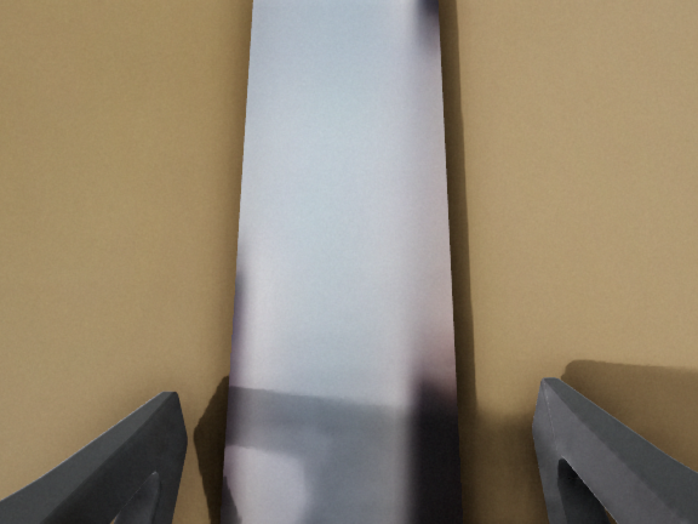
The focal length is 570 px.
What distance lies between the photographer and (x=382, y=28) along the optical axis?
0.125 meters

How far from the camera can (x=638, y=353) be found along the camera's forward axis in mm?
119

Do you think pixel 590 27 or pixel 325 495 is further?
pixel 590 27

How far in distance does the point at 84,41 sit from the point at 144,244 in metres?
0.051

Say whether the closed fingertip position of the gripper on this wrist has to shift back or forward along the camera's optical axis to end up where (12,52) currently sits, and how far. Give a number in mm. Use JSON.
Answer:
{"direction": "forward", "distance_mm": 24}

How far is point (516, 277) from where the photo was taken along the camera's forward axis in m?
0.123

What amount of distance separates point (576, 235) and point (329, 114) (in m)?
0.060

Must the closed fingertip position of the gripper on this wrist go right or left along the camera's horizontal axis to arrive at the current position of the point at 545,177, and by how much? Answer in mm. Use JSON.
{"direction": "right", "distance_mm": 42}

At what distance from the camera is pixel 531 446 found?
0.383 ft

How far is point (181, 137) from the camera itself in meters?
0.131

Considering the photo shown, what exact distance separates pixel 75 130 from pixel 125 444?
0.078 metres

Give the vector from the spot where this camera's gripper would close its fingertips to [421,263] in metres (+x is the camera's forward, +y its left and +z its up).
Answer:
(0.005, -0.013, 0.028)

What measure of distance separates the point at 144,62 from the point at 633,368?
0.129 m

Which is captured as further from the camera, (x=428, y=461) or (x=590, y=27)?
(x=590, y=27)

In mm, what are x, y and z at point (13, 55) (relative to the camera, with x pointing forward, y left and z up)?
(136, 78, 48)

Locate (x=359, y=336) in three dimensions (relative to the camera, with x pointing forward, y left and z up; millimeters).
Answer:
(115, -2, -15)

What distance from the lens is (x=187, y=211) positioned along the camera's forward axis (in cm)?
12.8

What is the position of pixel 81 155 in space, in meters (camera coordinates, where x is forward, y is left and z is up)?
(0.131, 0.061, 0.024)

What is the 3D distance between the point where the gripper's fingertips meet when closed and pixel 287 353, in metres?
0.018

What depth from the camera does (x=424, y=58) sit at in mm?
124

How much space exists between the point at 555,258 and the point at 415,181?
0.116 ft

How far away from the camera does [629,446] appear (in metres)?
0.078

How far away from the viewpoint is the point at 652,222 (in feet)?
0.404

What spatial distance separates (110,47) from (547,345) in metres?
0.120
